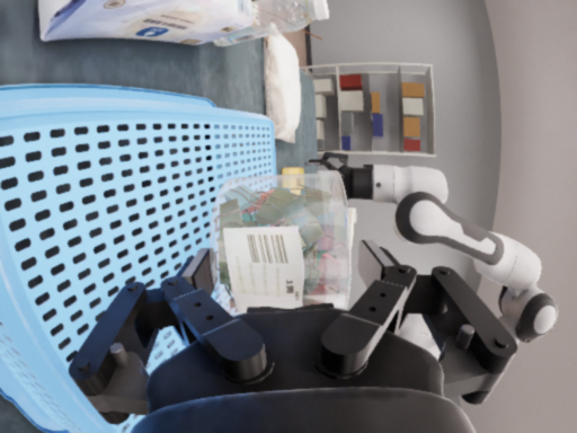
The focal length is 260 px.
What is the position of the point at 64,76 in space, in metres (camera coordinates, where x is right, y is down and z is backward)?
(-0.172, -0.108, -0.125)

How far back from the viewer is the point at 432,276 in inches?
3.89

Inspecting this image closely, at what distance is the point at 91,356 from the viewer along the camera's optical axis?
0.06 metres

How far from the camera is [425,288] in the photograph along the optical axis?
9.7 centimetres

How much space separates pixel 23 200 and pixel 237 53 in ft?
1.32

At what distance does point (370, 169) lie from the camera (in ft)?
1.85

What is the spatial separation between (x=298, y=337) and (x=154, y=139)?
0.799 feet

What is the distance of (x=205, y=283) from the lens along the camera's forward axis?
4.93 inches

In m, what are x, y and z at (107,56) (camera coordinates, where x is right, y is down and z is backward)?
(-0.159, -0.140, -0.158)

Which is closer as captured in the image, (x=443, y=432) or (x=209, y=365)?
(x=443, y=432)

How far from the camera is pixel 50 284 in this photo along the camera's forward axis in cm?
6.8

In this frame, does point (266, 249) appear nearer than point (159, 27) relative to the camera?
Yes

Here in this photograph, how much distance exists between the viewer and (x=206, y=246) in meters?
0.17

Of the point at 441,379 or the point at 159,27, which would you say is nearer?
the point at 441,379

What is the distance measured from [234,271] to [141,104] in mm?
101

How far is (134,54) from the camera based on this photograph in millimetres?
186

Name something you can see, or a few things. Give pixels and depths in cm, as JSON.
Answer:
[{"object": "blue basket", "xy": [46, 374], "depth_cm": 5.8}, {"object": "white bag", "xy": [285, 109], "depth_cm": 49.4}]

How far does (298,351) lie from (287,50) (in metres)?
0.56
